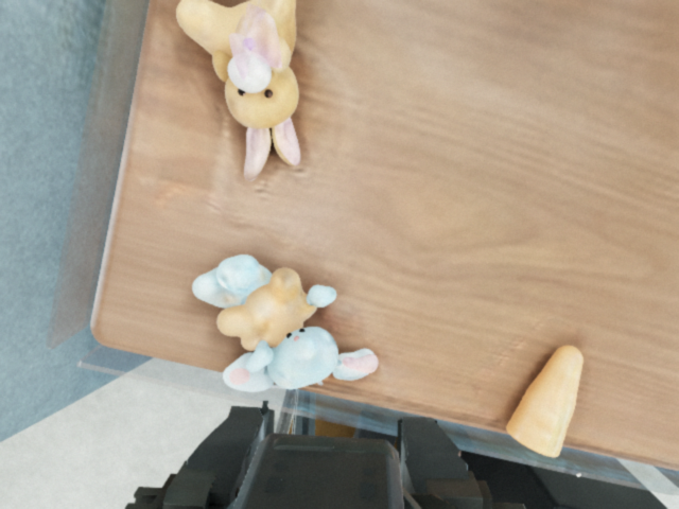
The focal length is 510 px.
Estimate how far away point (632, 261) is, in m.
0.287
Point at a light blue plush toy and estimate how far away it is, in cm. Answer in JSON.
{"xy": [298, 354], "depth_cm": 24.4}
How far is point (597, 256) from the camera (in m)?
0.286
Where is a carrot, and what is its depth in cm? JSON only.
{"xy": [557, 405], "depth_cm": 27.2}
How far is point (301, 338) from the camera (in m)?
0.247
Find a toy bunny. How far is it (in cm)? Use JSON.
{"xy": [254, 30], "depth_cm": 22.7}
